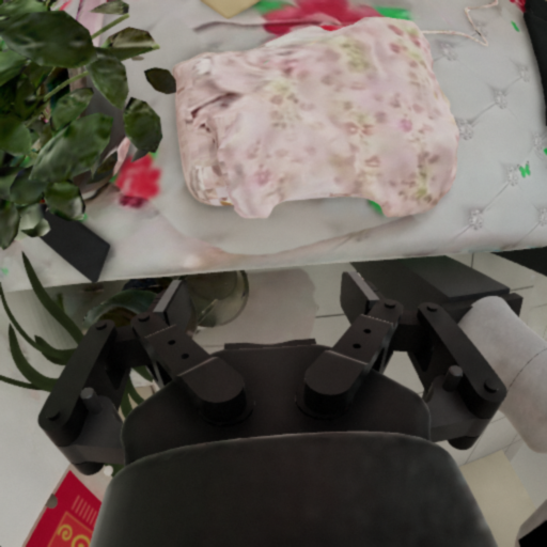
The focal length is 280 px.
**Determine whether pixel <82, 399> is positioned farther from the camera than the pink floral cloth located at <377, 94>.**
no

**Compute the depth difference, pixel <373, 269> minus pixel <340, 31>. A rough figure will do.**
56 centimetres

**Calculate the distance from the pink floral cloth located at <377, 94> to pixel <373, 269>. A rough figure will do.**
59 centimetres

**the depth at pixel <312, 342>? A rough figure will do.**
9 centimetres

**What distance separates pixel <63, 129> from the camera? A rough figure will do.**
7 centimetres

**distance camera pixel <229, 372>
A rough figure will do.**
6 centimetres

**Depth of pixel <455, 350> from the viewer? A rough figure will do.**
8 centimetres

